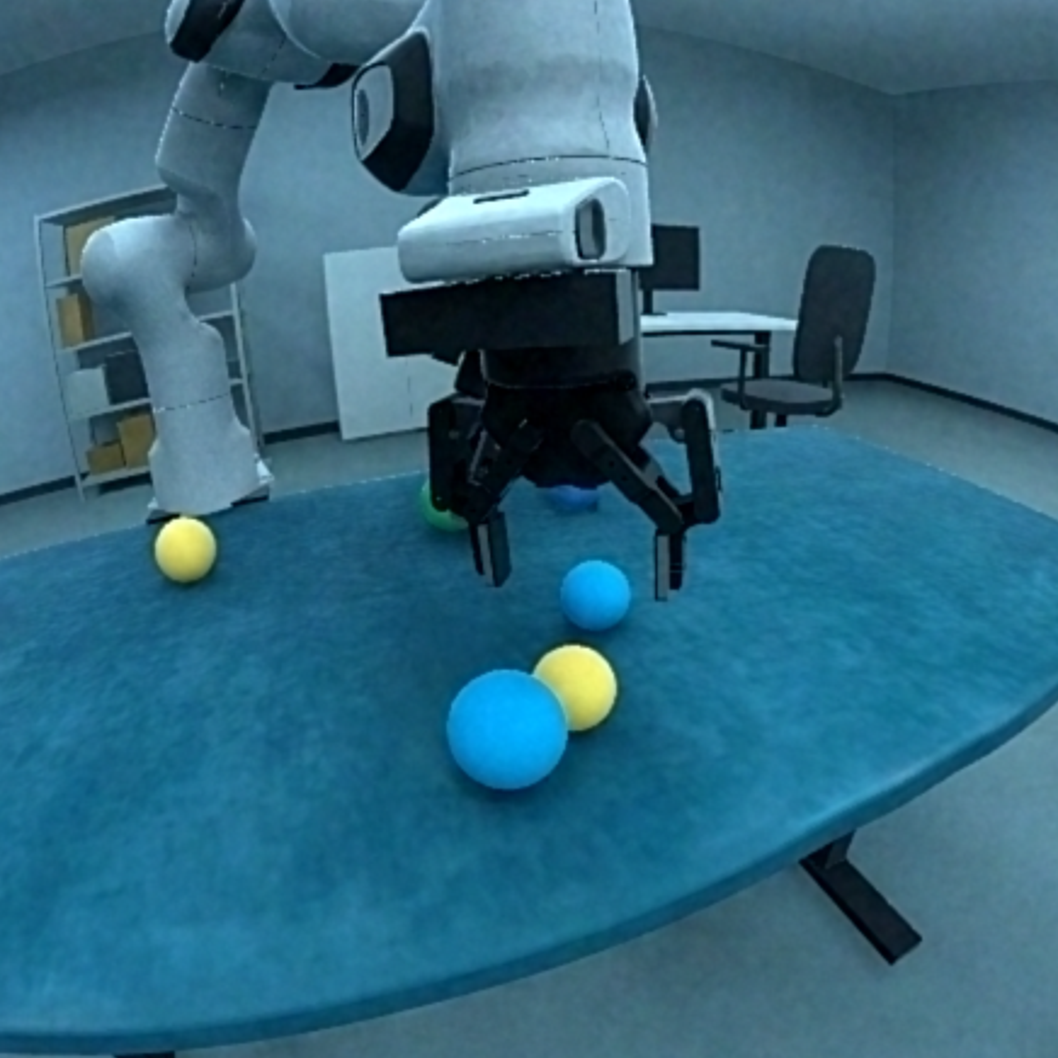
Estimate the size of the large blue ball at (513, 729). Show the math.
Actual size: about 6.1 cm
Edge pixels: (447, 729), (567, 729)
Apparent size = 567 - 447 = 120 px
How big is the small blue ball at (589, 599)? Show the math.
Actual size: about 5.0 cm
Edge pixels: (570, 619), (619, 570)
Apparent size = sqrt((619 - 570)^2 + (619 - 570)^2) = 69 px
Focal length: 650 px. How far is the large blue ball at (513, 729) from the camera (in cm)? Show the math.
Distance = focal length * actual size / apparent size = 650 * 6.1 / 120 = 33.0 cm
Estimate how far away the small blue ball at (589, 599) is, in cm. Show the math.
Distance = focal length * actual size / apparent size = 650 * 5.0 / 69 = 47.1 cm
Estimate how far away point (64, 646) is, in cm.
46.0
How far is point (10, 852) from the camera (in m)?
0.26
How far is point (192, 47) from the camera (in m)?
0.39
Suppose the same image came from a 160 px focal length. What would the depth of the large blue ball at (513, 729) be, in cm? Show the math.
Distance = focal length * actual size / apparent size = 160 * 6.1 / 120 = 8.1 cm
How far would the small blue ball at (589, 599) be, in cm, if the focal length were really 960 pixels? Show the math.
Distance = focal length * actual size / apparent size = 960 * 5.0 / 69 = 69.6 cm
